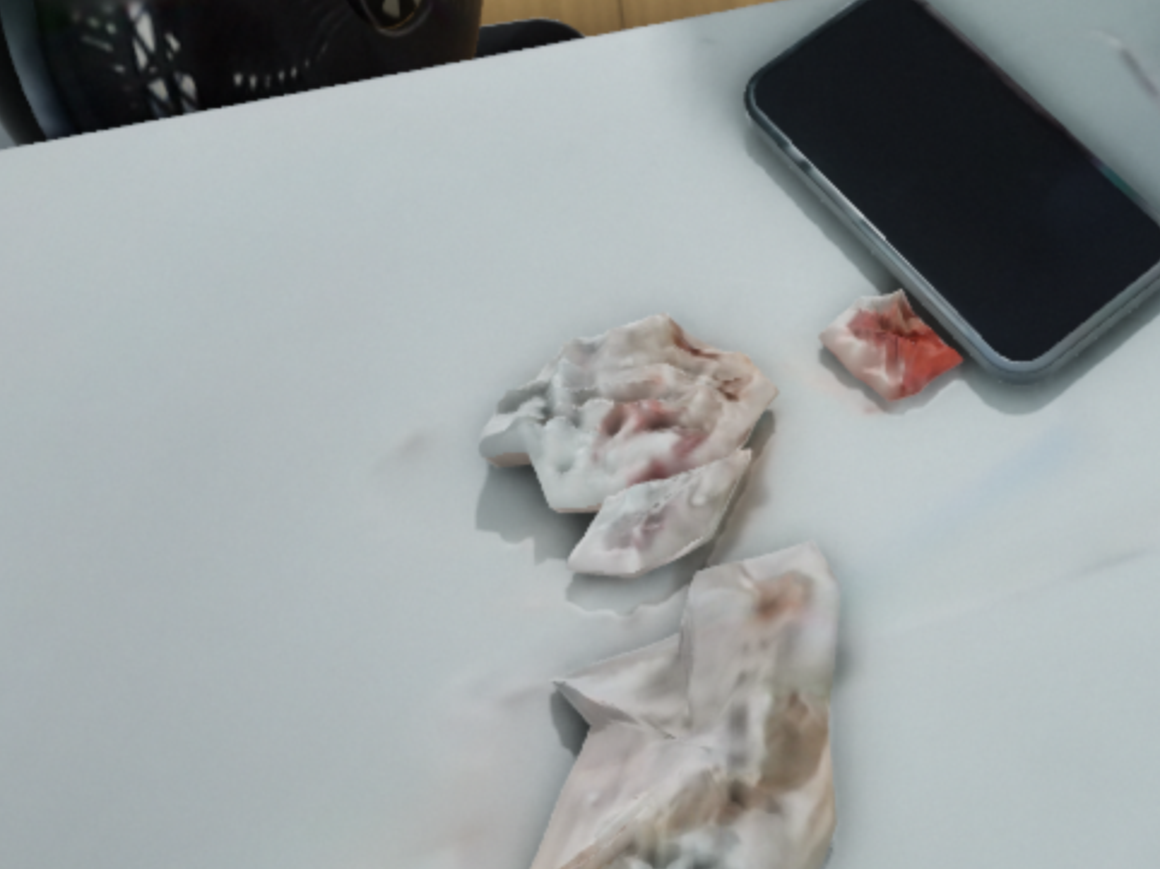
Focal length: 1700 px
Query: Estimate the black phone's real width, not how big it looks in the image.
Result: Around 7.9 cm across.
Query: distance camera the black phone
Result: Looks like 58.0 cm.
Query: For my lab report, what is the width of the small red tissue wad near (882, 323)?
Result: It's about 3.6 cm across.
Query: At what distance from the camera does the small red tissue wad near (882, 323) appear?
Result: Close to 55.3 cm.
